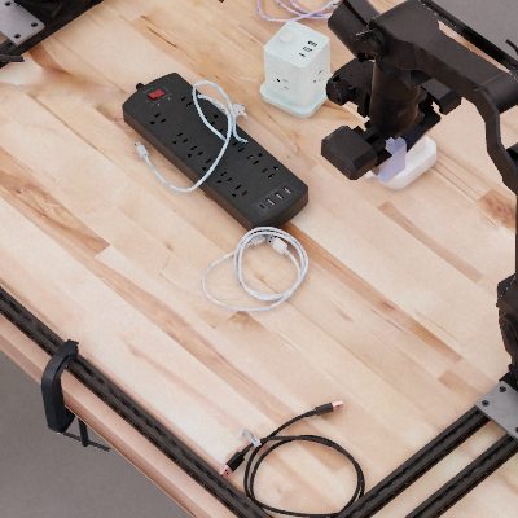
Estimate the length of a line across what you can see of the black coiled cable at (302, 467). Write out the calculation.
True span ≈ 13.2 cm
Edge pixels: (243, 485), (350, 454)
Span in pixels = √((350 − 243)² + (485 − 454)²) = 111 px
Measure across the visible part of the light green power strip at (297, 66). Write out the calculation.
True span ≈ 11.8 cm
Edge pixels: (293, 114), (301, 24)
Span in pixels = √((301 − 293)² + (114 − 24)²) = 90 px
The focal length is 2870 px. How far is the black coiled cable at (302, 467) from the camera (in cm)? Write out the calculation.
Distance = focal length × true span / span in pixels = 2870 × 13.2 / 111 = 341.3 cm
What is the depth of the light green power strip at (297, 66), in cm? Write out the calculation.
Distance = focal length × true span / span in pixels = 2870 × 11.8 / 90 = 376.3 cm
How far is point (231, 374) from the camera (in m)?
3.480
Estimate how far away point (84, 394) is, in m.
3.463
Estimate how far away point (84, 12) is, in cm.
387.2
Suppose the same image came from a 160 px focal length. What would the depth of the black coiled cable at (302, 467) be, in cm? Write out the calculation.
Distance = focal length × true span / span in pixels = 160 × 13.2 / 111 = 19.0 cm
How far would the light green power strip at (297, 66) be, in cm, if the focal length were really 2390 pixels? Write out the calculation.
Distance = focal length × true span / span in pixels = 2390 × 11.8 / 90 = 313.4 cm
